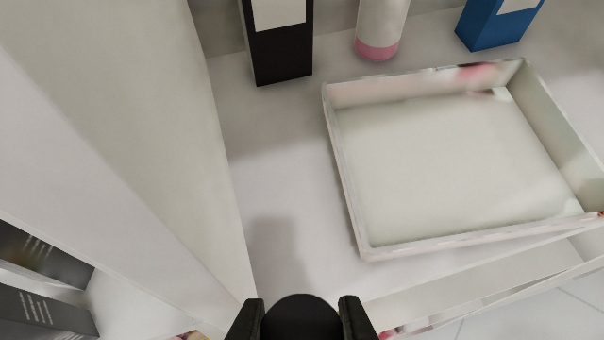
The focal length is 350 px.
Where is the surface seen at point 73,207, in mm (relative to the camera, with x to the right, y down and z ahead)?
(-40, 6, 60)

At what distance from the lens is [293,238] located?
0.950ft

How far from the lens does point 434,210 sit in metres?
0.297

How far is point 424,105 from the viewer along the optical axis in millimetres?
357

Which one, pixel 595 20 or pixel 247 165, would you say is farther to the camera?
pixel 595 20

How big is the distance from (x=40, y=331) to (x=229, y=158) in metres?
0.187

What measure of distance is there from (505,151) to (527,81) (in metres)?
0.076

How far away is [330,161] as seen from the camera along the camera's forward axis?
0.328 metres

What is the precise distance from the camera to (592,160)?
0.283m

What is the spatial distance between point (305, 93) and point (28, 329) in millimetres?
293

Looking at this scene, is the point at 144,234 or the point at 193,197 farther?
the point at 193,197

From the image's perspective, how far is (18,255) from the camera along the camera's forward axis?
206 millimetres

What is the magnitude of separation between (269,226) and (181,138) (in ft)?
0.610

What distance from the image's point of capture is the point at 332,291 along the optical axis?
26.7cm

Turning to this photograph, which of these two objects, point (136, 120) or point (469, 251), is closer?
point (136, 120)

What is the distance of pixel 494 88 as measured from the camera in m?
0.368

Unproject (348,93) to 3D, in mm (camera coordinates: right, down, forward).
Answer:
(46, -75, 341)
